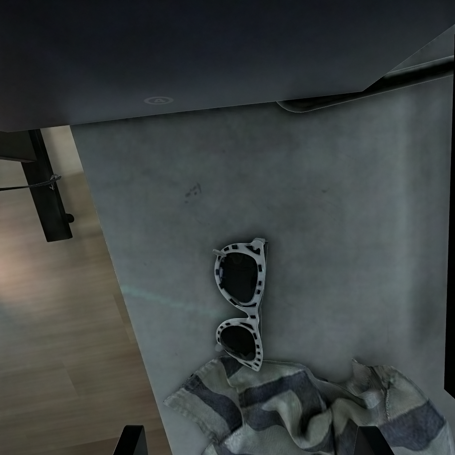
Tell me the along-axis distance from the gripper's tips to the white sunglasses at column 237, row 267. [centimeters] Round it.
The fingertips would draw even with the white sunglasses after a forward move of 9 cm.
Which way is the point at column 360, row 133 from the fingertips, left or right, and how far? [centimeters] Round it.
The TCP must translate sideways to align with the point at column 360, row 133, by 10 cm to the right.
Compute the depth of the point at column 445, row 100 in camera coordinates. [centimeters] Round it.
In camera coordinates, the point at column 445, row 100 has a depth of 17 cm.
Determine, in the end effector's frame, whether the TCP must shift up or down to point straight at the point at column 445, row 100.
In the end effector's frame, the vertical direction toward the point at column 445, row 100 is up.
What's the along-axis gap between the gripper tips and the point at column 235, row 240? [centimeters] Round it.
Counting only the direction the gripper points, the point at column 235, row 240 is ahead of the jaw tips by 10 cm.
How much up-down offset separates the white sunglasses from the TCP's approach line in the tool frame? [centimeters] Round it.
In the gripper frame, the vertical correction needed to align with the white sunglasses is 3 cm up.
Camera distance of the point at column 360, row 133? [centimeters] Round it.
The distance from the camera to the point at column 360, row 133 comes out to 17 cm.
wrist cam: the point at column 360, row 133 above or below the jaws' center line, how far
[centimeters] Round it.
In the eye-in-hand camera, the up/down gap between the gripper's aim and the point at column 360, row 133 is 14 cm up.
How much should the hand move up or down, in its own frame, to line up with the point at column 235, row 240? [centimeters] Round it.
The up/down offset of the point at column 235, row 240 from the tool axis, in the gripper's frame, is 5 cm up.
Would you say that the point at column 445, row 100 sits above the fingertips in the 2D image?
Yes.
